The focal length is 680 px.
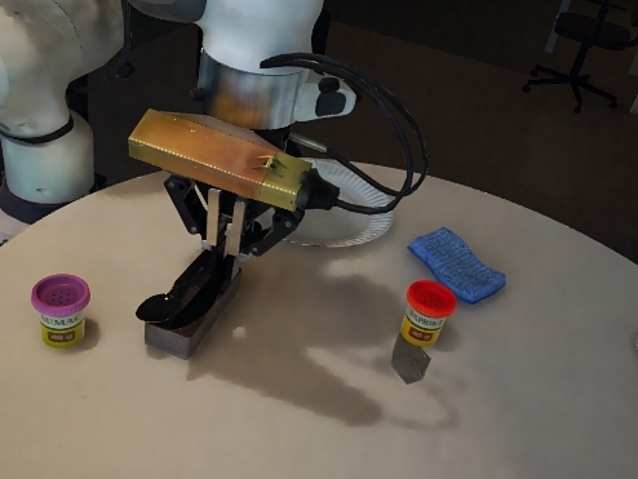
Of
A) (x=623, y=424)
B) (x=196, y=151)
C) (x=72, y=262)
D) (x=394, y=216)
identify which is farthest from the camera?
(x=394, y=216)

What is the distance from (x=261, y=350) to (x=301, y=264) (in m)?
0.156

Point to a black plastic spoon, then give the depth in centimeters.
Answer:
(162, 304), 66.1 centimeters

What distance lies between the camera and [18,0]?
0.721 meters

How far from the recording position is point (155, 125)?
502mm

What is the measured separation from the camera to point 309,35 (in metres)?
0.517

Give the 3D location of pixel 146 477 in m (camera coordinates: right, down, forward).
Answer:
(-0.138, 0.190, 0.541)

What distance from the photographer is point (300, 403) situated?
632 millimetres

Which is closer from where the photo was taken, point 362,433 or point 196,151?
point 196,151

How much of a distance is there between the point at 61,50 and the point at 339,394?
47.5 centimetres

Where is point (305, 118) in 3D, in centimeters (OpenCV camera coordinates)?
(-1.1, -9.9, 55.6)

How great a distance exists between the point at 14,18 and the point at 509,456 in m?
0.653

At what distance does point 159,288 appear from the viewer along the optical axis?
28.61 inches

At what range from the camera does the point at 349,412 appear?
0.634 metres

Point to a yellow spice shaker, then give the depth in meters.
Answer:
(424, 335), 0.713 meters

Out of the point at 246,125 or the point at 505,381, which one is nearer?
the point at 246,125

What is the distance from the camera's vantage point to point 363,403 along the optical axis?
646 millimetres

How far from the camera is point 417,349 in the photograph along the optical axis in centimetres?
72.1

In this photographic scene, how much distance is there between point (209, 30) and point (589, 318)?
0.567 meters
